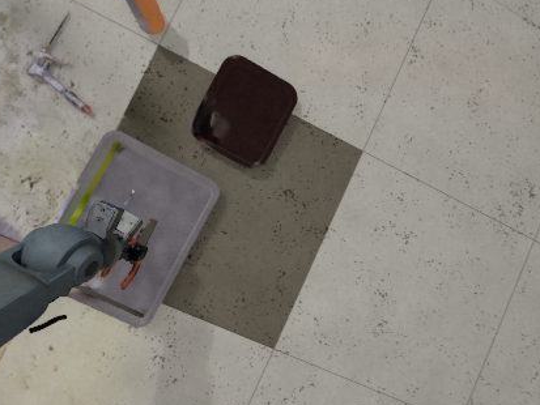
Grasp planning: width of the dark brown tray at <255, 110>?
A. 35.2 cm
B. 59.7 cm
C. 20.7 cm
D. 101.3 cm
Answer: C
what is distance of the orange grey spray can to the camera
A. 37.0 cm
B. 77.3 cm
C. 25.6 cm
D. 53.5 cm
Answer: B
